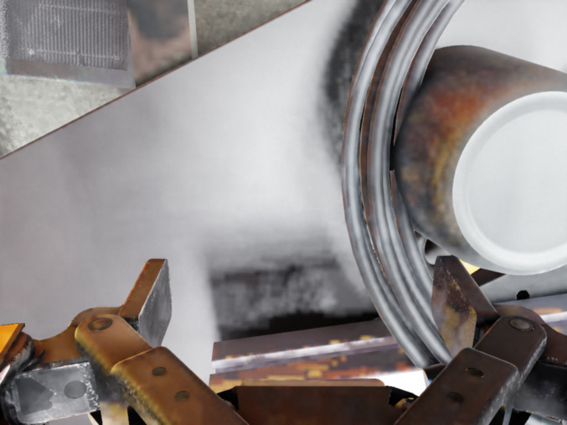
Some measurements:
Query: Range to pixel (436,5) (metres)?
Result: approximately 0.174 m
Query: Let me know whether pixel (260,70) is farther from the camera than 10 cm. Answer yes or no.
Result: yes
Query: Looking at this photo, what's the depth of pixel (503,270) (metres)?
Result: approximately 0.163 m
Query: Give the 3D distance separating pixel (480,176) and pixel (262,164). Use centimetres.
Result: approximately 9.4 cm
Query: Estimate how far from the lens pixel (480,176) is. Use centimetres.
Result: approximately 15.3 cm
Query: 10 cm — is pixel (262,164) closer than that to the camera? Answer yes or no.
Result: no
